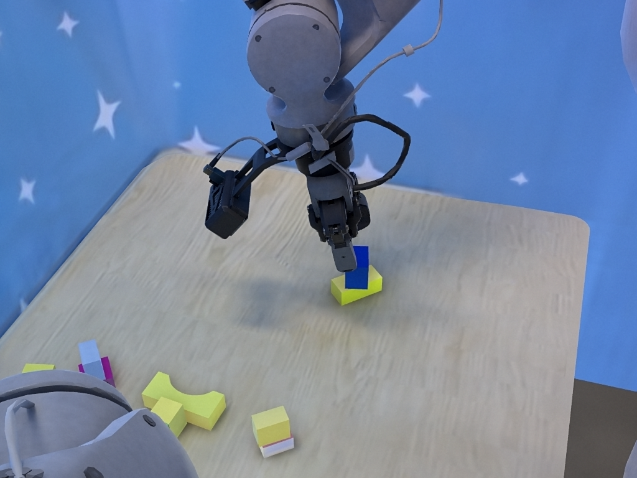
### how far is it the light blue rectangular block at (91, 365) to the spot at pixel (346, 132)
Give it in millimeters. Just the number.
330

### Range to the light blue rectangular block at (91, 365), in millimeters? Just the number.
732

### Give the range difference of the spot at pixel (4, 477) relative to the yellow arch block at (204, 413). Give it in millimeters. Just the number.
-536

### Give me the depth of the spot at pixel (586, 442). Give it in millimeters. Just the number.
1574

